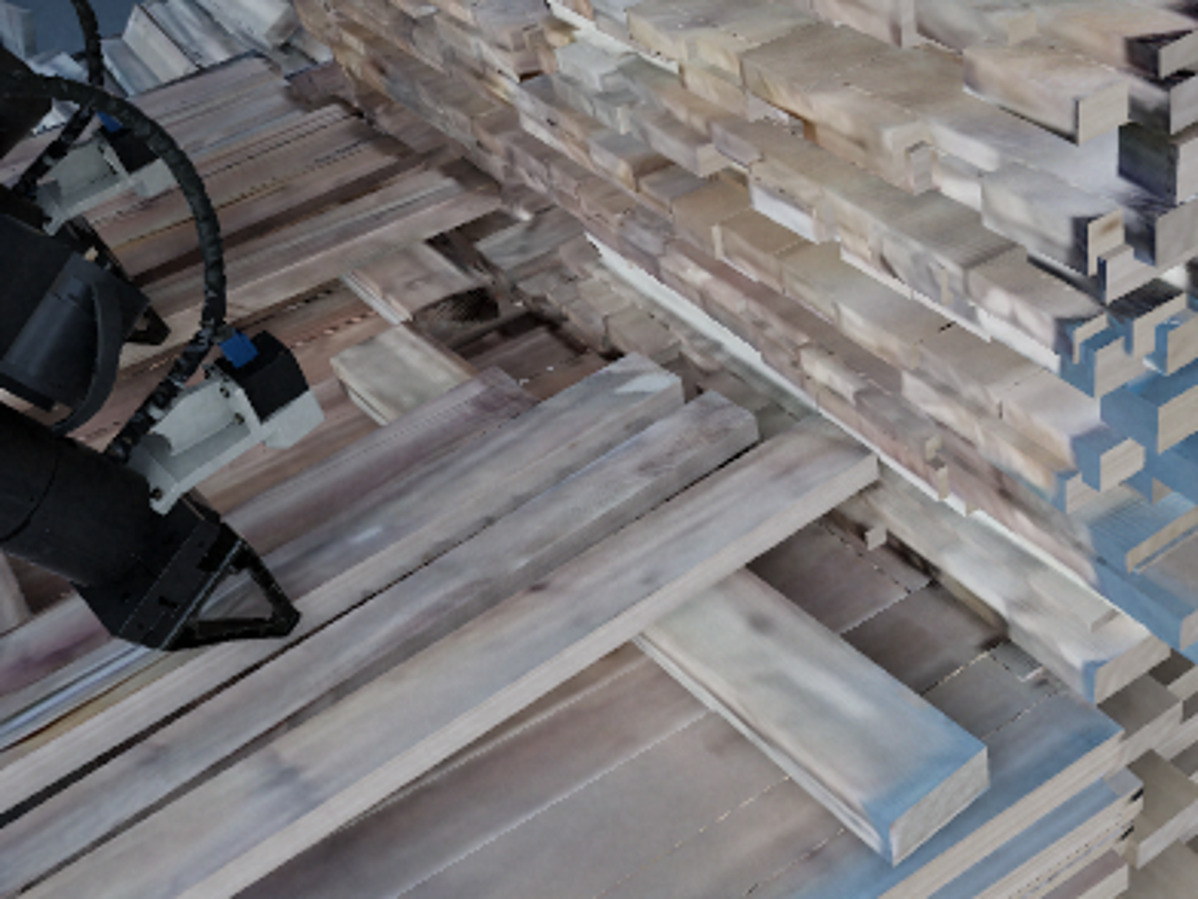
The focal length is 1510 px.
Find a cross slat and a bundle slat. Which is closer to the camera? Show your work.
Cross slat: pixel (896, 759), depth ≈ 66.1 cm
Bundle slat: pixel (435, 209), depth ≈ 109.1 cm
Depths: 66.1 < 109.1
Closer to the camera: cross slat
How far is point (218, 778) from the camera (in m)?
0.687
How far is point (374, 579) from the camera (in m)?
0.786
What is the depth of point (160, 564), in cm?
67.4
